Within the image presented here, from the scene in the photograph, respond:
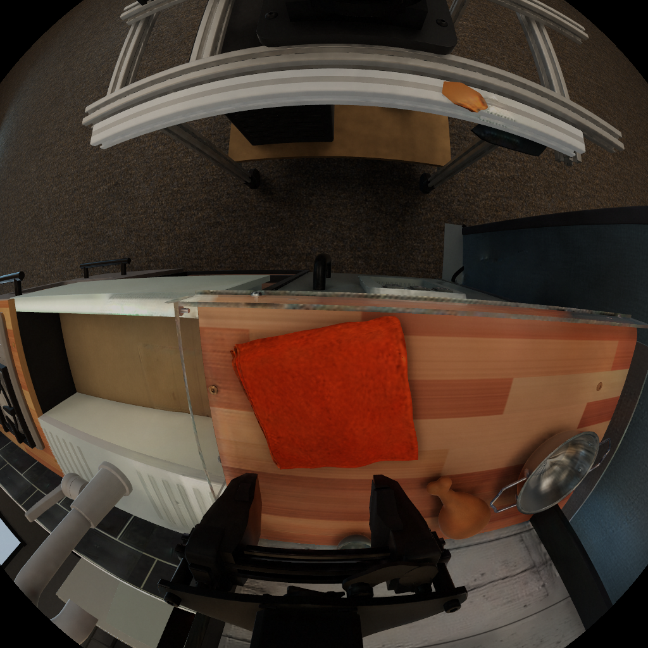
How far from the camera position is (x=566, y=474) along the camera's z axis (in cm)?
17.6

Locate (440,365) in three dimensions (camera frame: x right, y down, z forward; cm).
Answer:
(7.5, 2.7, 16.7)

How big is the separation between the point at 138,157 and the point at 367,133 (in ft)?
2.30

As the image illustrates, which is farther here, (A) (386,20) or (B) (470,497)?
(B) (470,497)

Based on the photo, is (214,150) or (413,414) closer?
(413,414)

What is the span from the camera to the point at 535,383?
6.55 inches

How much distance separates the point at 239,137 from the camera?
17.79 inches

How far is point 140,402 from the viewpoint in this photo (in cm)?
31.1

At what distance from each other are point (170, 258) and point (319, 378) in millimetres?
719

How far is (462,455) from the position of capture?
7.26 inches

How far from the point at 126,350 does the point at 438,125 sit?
2.153 ft

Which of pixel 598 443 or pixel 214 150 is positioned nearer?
pixel 598 443

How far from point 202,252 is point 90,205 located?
528 millimetres

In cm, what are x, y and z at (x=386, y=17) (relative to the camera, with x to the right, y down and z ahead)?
(3.9, -19.2, 9.4)

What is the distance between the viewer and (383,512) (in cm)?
8.6

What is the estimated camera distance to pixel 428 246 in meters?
0.65

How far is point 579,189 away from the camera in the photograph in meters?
0.55

